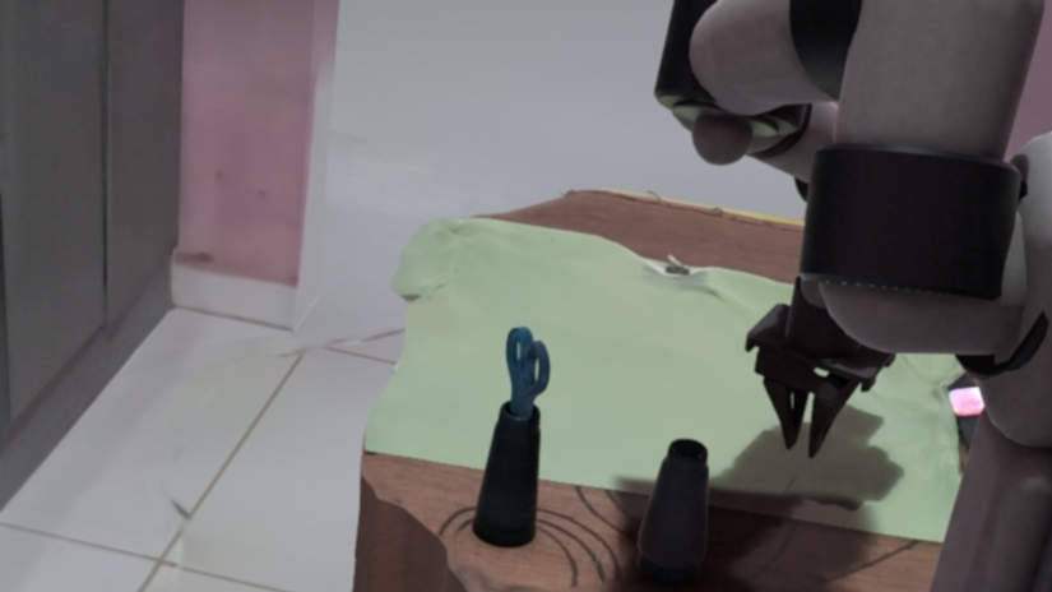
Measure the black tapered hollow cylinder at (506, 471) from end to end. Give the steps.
True size: about 10.5 cm
Opposite edges: (503, 548), (510, 405)
Size in the image = sqrt((510 - 503)^2 + (548 - 405)^2) = 143 px
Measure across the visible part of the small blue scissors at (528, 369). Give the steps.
True size: about 6.5 cm
Opposite edges: (528, 328), (528, 418)
Size in the image = 418 - 328 = 90 px
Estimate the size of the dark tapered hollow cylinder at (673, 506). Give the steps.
True size: about 10.9 cm
Opposite edges: (669, 585), (678, 439)
Size in the image = sqrt((678 - 669)^2 + (585 - 439)^2) = 146 px
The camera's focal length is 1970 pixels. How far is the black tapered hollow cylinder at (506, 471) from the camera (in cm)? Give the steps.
Depth = focal length * true size / size in the image = 1970 * 10.5 / 143 = 144.7 cm
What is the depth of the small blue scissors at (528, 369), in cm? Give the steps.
Depth = focal length * true size / size in the image = 1970 * 6.5 / 90 = 142.3 cm
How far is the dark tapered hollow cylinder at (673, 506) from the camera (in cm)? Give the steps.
Depth = focal length * true size / size in the image = 1970 * 10.9 / 146 = 147.1 cm
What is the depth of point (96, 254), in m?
2.557
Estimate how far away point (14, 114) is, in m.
2.221
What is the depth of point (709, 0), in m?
1.102
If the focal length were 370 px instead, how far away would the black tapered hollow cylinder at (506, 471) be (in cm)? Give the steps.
Depth = focal length * true size / size in the image = 370 * 10.5 / 143 = 27.2 cm
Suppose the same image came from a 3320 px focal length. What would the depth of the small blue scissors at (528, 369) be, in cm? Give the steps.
Depth = focal length * true size / size in the image = 3320 * 6.5 / 90 = 239.8 cm
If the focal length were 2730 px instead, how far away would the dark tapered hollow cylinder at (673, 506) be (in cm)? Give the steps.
Depth = focal length * true size / size in the image = 2730 * 10.9 / 146 = 203.8 cm
